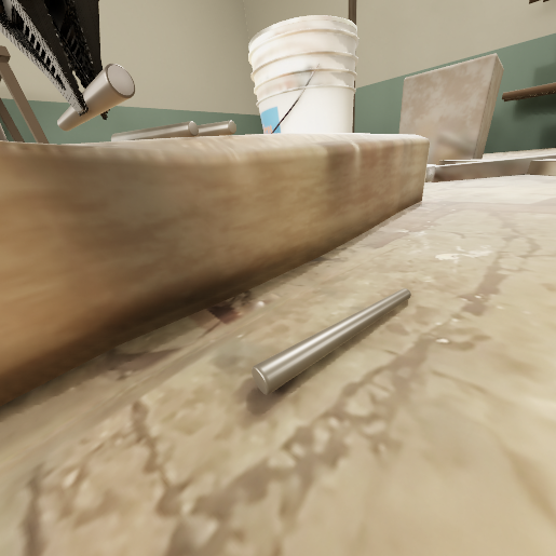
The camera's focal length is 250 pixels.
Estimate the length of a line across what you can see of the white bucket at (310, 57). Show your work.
Physical size ≈ 29.3 cm
Opposite edges: (251, 75), (356, 73)
Size in pixels = √((356 - 251)² + (75 - 73)²) = 105 px
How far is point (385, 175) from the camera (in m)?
0.435
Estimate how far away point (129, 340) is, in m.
0.209
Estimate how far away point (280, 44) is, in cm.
61.3
